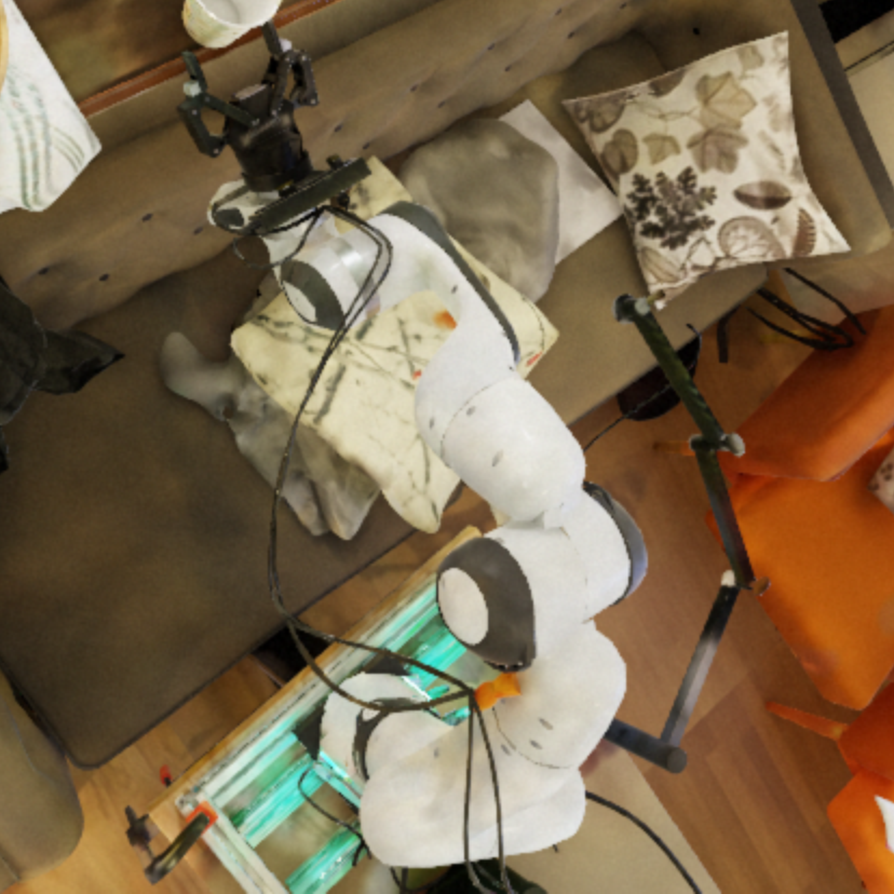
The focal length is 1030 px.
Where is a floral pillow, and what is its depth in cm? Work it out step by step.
Location: (737, 160)
Endpoints: (675, 71), (737, 265)
Size in pixels = √((737 - 675)² + (265 - 71)²) = 204 px
Actual size ≈ 37.5 cm
Depth = focal length × actual size / size in pixels = 1030 × 37.5 / 204 = 189.3 cm
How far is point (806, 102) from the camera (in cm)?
189.3
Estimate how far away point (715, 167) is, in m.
1.866
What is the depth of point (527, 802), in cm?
100.7
